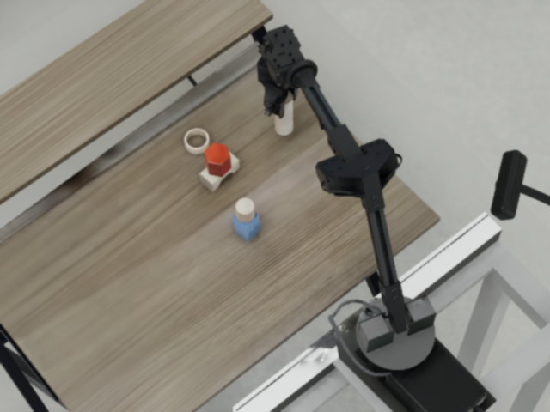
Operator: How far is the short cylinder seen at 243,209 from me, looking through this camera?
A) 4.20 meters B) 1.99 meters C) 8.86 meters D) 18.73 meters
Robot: B) 1.99 meters
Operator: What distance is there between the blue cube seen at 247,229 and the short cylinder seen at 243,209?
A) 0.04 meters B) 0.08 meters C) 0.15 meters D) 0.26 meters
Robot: A) 0.04 meters
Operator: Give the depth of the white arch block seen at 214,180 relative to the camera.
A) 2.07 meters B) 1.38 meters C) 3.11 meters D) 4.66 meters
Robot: A) 2.07 meters
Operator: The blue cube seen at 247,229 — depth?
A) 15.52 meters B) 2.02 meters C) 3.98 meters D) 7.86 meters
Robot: B) 2.02 meters
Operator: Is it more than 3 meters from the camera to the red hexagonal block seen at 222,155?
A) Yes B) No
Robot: B) No
